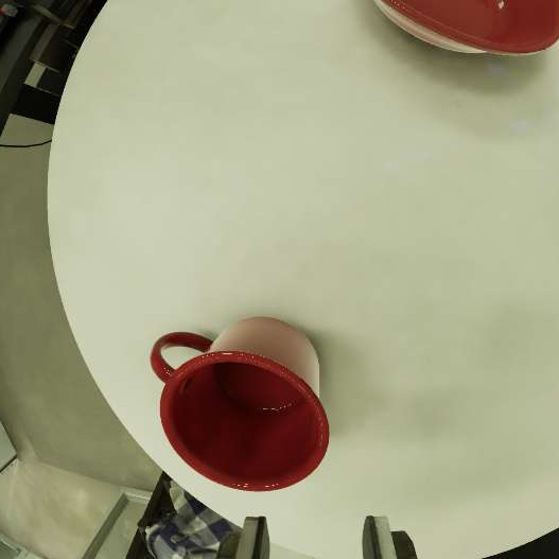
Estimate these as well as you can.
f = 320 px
Is the gripper to the left of the red mug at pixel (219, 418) in the image?

no

How should I move, left or right, to get my gripper in line with the spot at pixel (275, 465)?

It's left for the spot at pixel (275, 465).

how far forward must the claw go to be level with the red mug

The red mug: 11.0 cm.

